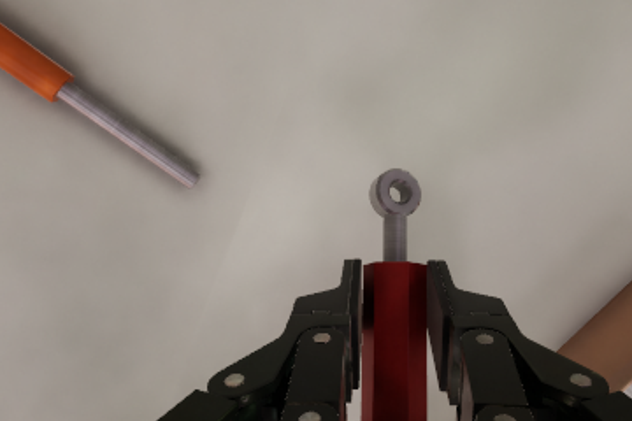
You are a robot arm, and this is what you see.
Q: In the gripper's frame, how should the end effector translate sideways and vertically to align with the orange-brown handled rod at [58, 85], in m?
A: Go 0.126 meters left and 0.058 meters up.
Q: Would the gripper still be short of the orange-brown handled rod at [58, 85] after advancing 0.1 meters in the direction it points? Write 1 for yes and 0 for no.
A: 0
